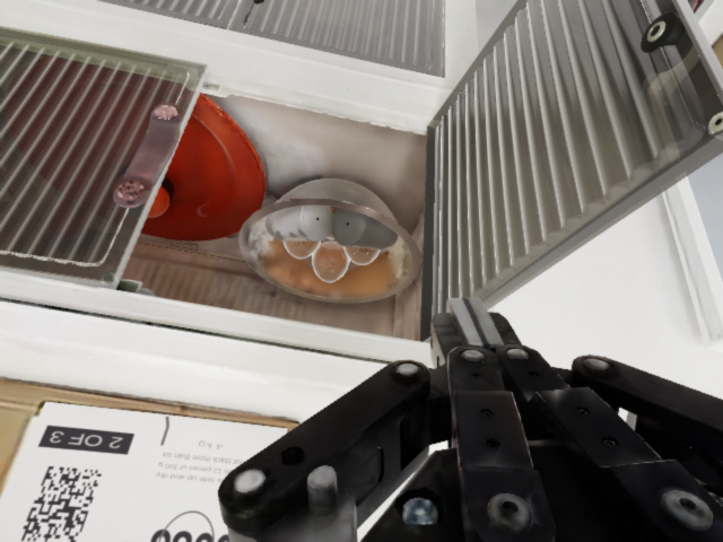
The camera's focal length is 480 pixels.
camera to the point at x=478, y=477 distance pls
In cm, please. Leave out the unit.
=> 7.7
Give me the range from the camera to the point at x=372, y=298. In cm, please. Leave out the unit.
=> 59.0
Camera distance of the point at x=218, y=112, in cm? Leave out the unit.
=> 43.3
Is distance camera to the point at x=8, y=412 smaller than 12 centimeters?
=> No
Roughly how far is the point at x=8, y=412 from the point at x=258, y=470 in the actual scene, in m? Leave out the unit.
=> 0.300
